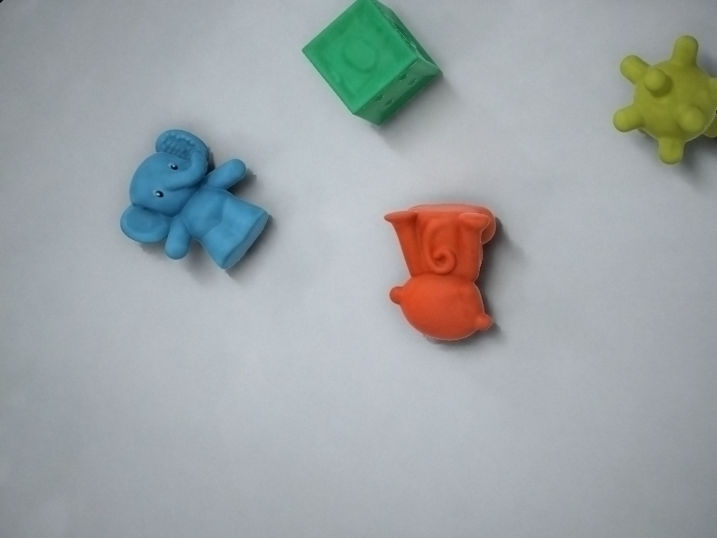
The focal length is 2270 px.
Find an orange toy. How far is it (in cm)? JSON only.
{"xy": [450, 266], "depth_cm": 137.2}
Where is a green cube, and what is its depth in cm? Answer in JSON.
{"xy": [371, 52], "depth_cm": 138.2}
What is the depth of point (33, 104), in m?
1.509
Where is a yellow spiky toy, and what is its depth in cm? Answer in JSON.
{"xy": [667, 98], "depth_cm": 132.0}
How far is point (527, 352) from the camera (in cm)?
139.2
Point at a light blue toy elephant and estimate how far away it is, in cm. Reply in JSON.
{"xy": [161, 187], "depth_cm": 143.4}
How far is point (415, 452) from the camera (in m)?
1.408
